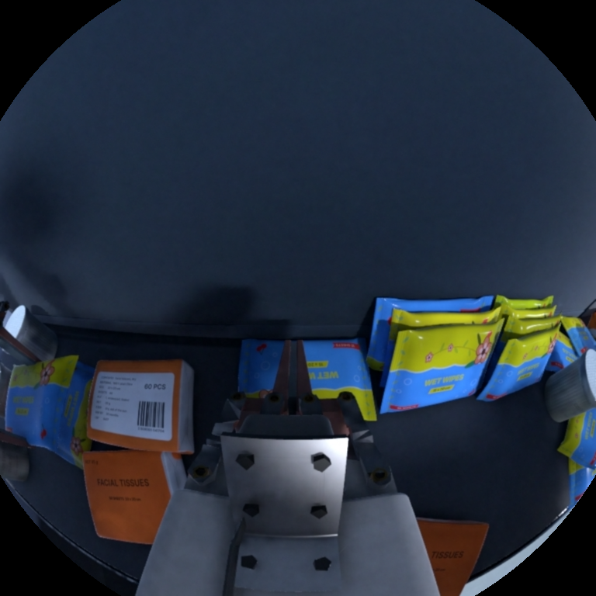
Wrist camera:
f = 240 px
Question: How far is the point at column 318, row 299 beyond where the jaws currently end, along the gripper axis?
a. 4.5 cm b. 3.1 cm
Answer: b

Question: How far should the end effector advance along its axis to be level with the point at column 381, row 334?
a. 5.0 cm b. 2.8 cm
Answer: b

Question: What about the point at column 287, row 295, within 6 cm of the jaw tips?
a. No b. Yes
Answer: b

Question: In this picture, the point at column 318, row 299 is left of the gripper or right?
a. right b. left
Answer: a

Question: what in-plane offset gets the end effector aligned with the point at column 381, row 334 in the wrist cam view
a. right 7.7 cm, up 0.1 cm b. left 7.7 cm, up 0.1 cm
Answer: a

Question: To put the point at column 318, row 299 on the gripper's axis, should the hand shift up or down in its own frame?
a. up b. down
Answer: a

